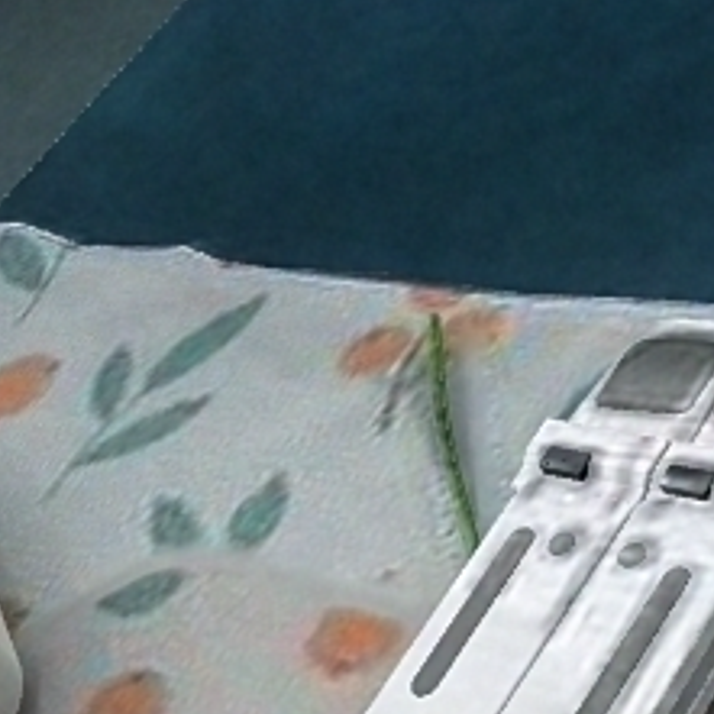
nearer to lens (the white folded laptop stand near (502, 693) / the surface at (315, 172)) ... the white folded laptop stand near (502, 693)
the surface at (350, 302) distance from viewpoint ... 535 millimeters
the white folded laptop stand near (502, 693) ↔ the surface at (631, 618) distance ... 29 millimeters
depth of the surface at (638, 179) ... 515 millimeters
